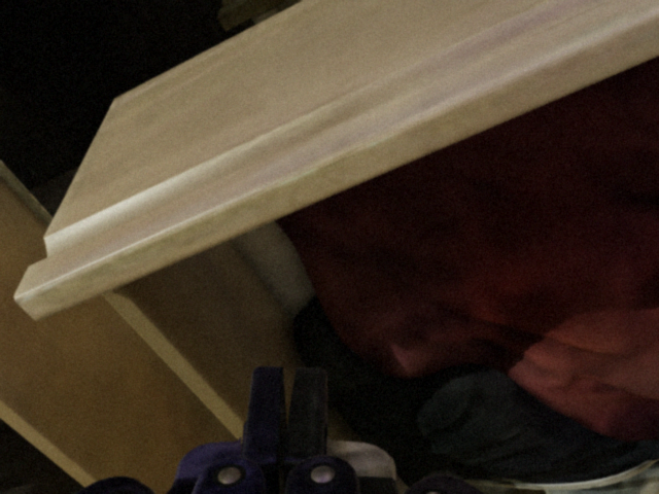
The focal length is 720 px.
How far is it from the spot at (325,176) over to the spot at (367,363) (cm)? 26.5 cm
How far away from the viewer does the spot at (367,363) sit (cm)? 52.2 cm
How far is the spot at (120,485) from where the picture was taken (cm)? 11.9 cm
